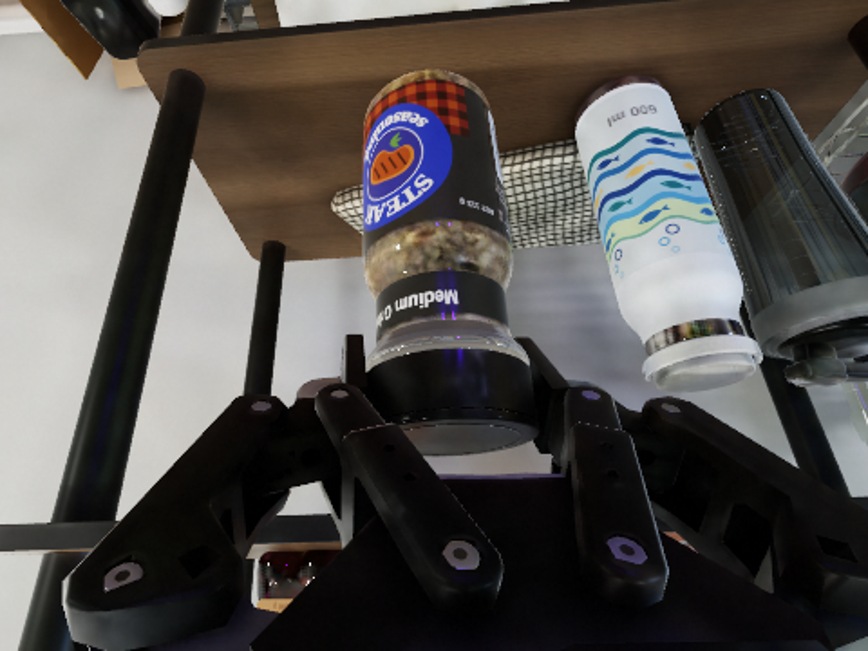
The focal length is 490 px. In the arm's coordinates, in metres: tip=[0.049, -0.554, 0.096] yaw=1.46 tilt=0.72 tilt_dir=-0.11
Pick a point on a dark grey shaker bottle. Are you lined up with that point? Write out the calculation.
Dark grey shaker bottle: at (780, 179)
Spot straight below the gripper: (422, 151)
Gap right in the picture ≈ 0.292 m
Gap up in the picture ≈ -0.102 m
Picture right, in the arm's axes = (cos(yaw), sin(yaw)) = (cos(1.46), sin(1.46)) = (0.111, 0.994)
Picture up, in the arm's axes = (-sin(yaw), cos(yaw)) = (-0.994, 0.111)
Move = gap right × picture right + gap up × picture up = 0.292 × (0.111, 0.994) + (-0.102) × (-0.994, 0.111) = (0.134, 0.279) m
Goal = tip + move = (0.049, -0.554) + (0.134, 0.279) = (0.183, -0.275) m
Distance to move = √(0.134² + 0.279²) = 0.310 m
Lined up (within 0.02 m)? 0.310 ≥ 0.02, so no
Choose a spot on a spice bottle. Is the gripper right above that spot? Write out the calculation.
Spice bottle: at (443, 150)
Spot straight below the gripper: (422, 151)
Gap right in the picture ≈ -0.001 m
Gap up in the picture ≈ 0.041 m
Picture right, in the arm's axes = (cos(yaw), sin(yaw)) = (cos(1.46), sin(1.46)) = (0.111, 0.994)
Picture up, in the arm's axes = (-sin(yaw), cos(yaw)) = (-0.994, 0.111)
Move = gap right × picture right + gap up × picture up = -0.001 × (0.111, 0.994) + 0.041 × (-0.994, 0.111) = (-0.041, 0.004) m
Goal = tip + move = (0.049, -0.554) + (-0.041, 0.004) = (0.008, -0.550) m
Distance to move = √((-0.041)² + 0.004²) = 0.041 m
Lined up (within 0.02 m)? 0.041 ≥ 0.02, so no
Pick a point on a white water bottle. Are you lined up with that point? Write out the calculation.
White water bottle: at (628, 127)
Spot straight below the gripper: (422, 151)
Gap right in the picture ≈ 0.179 m
Gap up in the picture ≈ -0.097 m (as if seen from straight overhead; perspective puts the point's pixel above the landing spot)
Picture right, in the arm's axes = (cos(yaw), sin(yaw)) = (cos(1.46), sin(1.46)) = (0.111, 0.994)
Picture up, in the arm's axes = (-sin(yaw), cos(yaw)) = (-0.994, 0.111)
Move = gap right × picture right + gap up × picture up = 0.179 × (0.111, 0.994) + (-0.097) × (-0.994, 0.111) = (0.116, 0.167) m
Goal = tip + move = (0.049, -0.554) + (0.116, 0.167) = (0.165, -0.387) m
Distance to move = √(0.116² + 0.167²) = 0.203 m
Lined up (within 0.02 m)? 0.203 ≥ 0.02, so no
